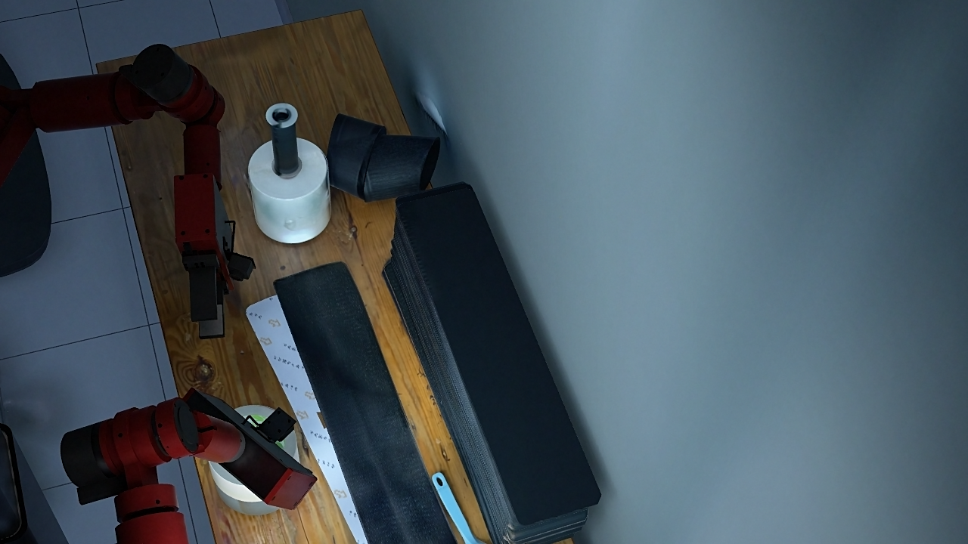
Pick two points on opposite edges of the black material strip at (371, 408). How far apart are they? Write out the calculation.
Real span ≈ 10.1 cm
Edge pixels: (326, 427), (399, 398)
Span in the image = √((399 - 326)² + (427 - 398)²) = 79 px
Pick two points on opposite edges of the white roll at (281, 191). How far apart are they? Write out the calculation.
Real span ≈ 10.3 cm
Edge pixels: (251, 194), (329, 187)
Span in the image = √((329 - 251)² + (194 - 187)²) = 78 px
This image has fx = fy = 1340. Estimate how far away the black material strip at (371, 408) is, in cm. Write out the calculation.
Depth = focal length · real span / span in the image = 1340 · 10.1 / 79 = 171.3 cm
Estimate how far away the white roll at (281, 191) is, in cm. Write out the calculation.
Depth = focal length · real span / span in the image = 1340 · 10.3 / 78 = 176.9 cm
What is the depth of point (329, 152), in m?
1.828
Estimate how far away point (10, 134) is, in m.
1.606
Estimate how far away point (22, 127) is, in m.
1.627
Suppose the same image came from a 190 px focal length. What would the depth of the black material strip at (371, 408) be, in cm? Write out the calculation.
Depth = focal length · real span / span in the image = 190 · 10.1 / 79 = 24.3 cm
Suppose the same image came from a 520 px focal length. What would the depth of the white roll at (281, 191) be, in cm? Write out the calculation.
Depth = focal length · real span / span in the image = 520 · 10.3 / 78 = 68.7 cm
